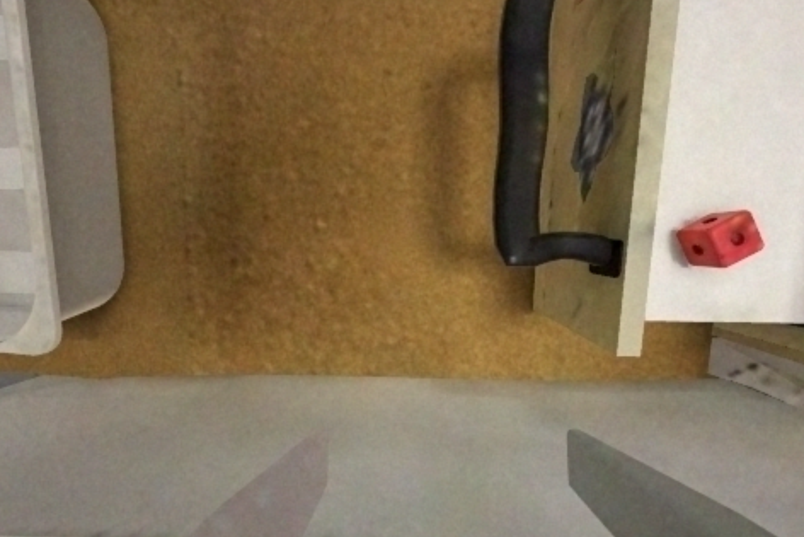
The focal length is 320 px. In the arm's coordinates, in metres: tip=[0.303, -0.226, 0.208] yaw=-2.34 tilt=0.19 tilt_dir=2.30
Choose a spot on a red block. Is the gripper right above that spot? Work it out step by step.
Red block: pixel (719, 239)
Going straight down, the gripper lands at: (424, 306)
Error right in the picture: about 0.215 m
Error up in the picture: about 0.076 m
Picture right, in the arm's axes = (cos(yaw), sin(yaw)) = (cos(-2.34), sin(-2.34)) = (-0.696, -0.718)
Picture up, in the arm's axes = (-sin(yaw), cos(yaw)) = (0.718, -0.696)
Move = error right * picture right + error up * picture up = 0.215 * (-0.696, -0.718) + 0.076 * (0.718, -0.696) = (-0.095, -0.207) m
Goal = tip + move = (0.303, -0.226) + (-0.095, -0.207) = (0.208, -0.433) m
Length of the move = sqrt((-0.095)^2 + (-0.207)^2) = 0.228 m
Lined up (within 0.02 m)? 0.228 >= 0.02, so no
